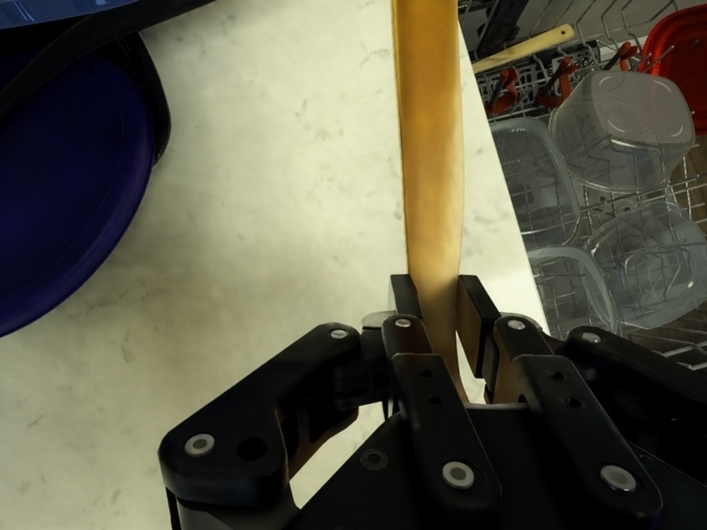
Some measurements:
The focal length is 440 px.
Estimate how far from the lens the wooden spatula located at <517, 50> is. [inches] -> 27.0 in.
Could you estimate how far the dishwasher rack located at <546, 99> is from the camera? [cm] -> 66.1 cm.
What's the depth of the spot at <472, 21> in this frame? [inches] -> 33.9 in.
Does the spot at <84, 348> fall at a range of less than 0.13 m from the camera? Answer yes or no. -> No.
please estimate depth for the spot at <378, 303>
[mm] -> 285 mm.
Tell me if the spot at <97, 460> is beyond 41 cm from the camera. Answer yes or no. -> No.
